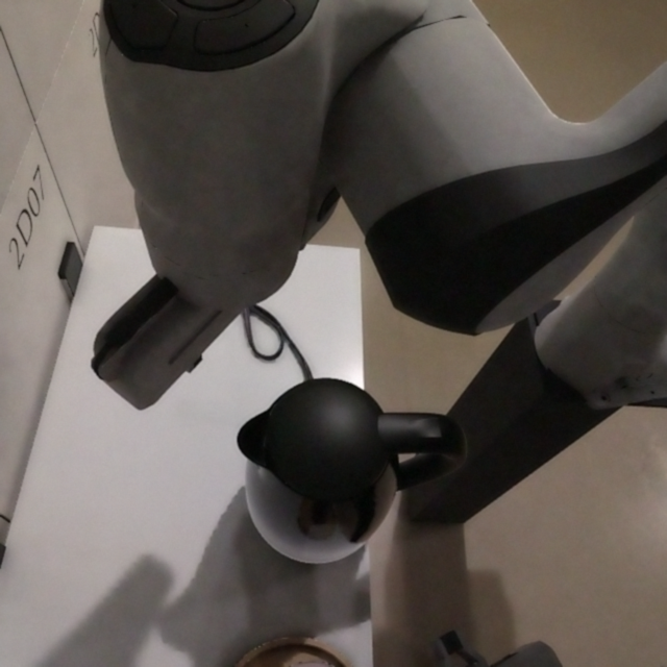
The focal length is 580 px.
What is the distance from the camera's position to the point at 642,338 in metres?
0.724

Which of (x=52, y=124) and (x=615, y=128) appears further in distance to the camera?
(x=52, y=124)

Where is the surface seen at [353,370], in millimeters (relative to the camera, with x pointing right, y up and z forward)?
(28, -50, 792)

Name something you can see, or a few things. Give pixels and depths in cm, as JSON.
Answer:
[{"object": "black power cord", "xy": [249, 335], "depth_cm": 79.0}, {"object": "black electric kettle", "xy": [312, 467], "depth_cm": 47.9}]

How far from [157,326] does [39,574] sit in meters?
0.442

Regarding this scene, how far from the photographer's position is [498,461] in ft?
3.510

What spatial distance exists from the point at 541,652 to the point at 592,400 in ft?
1.147

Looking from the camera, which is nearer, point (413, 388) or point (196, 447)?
point (196, 447)

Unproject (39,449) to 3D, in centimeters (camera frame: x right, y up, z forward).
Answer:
(-34.3, -13.6, 67.9)

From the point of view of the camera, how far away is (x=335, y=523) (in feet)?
1.667

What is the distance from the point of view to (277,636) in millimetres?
614

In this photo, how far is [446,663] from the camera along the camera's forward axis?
0.565 m

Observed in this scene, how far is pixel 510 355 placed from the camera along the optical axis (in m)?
0.938

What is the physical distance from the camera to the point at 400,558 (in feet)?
4.628

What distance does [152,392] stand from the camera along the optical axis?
0.356m

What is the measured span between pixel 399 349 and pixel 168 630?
1203 mm

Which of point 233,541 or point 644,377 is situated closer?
point 233,541

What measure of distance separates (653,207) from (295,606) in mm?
574
